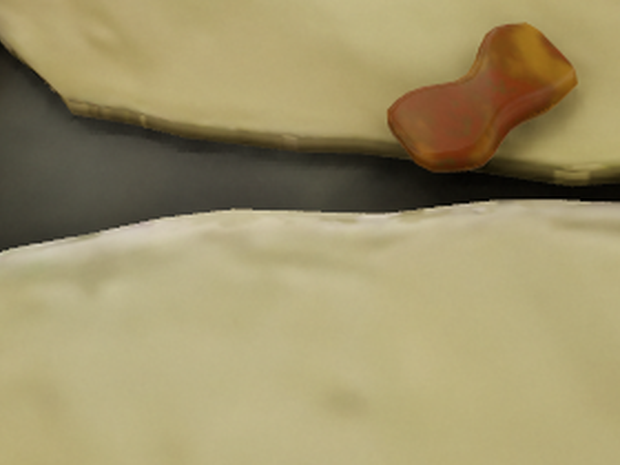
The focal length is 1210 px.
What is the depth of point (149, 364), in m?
0.20
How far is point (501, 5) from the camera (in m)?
0.22
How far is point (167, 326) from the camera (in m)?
0.20
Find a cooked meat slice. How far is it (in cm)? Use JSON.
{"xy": [525, 60], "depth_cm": 21.0}
